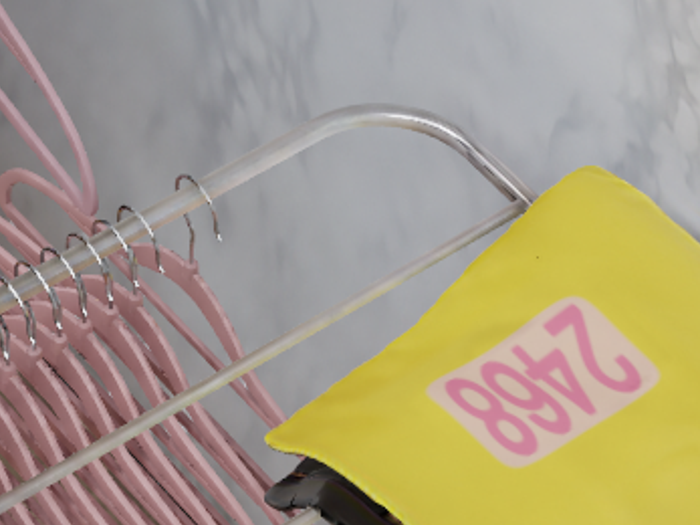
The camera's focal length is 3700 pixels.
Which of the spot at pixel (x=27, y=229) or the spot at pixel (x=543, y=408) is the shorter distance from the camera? The spot at pixel (x=543, y=408)
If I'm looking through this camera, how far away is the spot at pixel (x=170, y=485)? 2.3 metres
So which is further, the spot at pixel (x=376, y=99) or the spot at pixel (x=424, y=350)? The spot at pixel (x=376, y=99)
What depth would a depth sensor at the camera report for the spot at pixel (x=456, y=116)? 2.5 metres
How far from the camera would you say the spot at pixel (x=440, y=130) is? 2.3 metres
